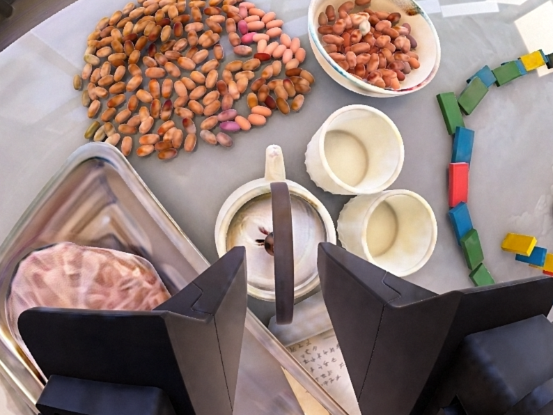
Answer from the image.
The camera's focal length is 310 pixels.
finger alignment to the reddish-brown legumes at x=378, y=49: Right: 10.1 centimetres, then up: 11.2 centimetres
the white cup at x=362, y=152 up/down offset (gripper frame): Up: 1.4 centimetres
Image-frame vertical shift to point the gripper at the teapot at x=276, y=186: Up
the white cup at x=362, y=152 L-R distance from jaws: Right: 8.7 centimetres
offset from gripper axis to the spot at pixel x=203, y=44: Left: 5.5 centimetres, then up: 11.3 centimetres
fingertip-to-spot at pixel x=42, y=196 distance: 23.1 centimetres
